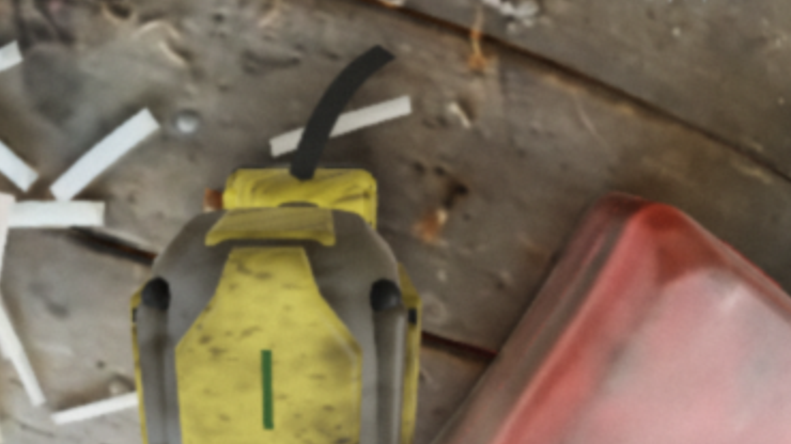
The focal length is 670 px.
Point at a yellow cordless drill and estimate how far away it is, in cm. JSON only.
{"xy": [225, 413], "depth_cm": 10.8}
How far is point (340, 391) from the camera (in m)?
0.107
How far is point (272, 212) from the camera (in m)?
0.129
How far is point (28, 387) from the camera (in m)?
0.352
